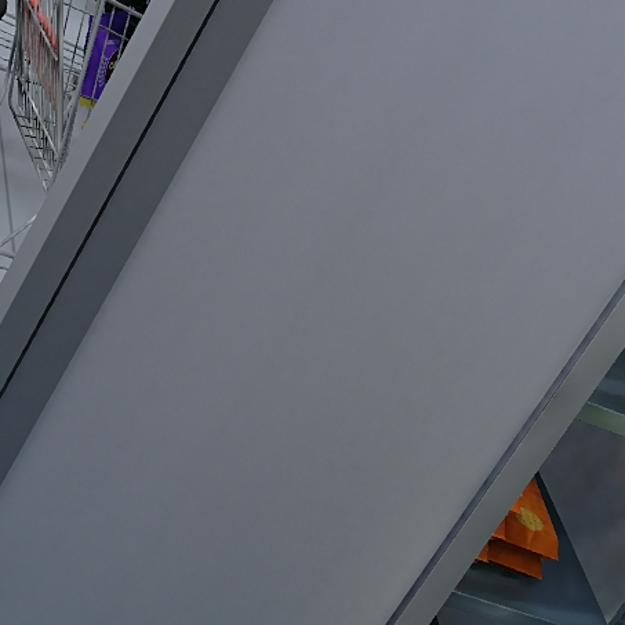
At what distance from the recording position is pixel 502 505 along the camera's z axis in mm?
2833

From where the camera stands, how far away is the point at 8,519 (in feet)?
8.268

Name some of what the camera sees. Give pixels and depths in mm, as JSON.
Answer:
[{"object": "orange biscuit pack", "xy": [509, 559], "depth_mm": 3156}, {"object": "wire shopping cart", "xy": [44, 64], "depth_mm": 3485}]

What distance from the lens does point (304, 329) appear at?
2500 millimetres

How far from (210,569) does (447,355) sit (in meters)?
0.437

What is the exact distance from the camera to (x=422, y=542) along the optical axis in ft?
9.325

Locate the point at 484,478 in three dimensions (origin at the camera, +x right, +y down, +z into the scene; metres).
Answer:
(0.241, 0.231, 2.804)

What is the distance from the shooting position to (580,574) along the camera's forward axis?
3296mm

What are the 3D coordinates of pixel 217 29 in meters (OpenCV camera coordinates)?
(-0.102, -0.304, 2.158)

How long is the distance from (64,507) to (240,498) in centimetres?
24.4

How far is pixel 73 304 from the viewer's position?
2.323 meters

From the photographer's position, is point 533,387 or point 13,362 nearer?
point 13,362

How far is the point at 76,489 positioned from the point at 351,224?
487 mm

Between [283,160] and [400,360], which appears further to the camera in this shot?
[400,360]

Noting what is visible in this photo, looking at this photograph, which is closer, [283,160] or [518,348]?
[283,160]

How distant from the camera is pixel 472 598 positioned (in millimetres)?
3064

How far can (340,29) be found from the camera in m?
2.234

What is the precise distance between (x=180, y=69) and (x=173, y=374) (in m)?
0.449
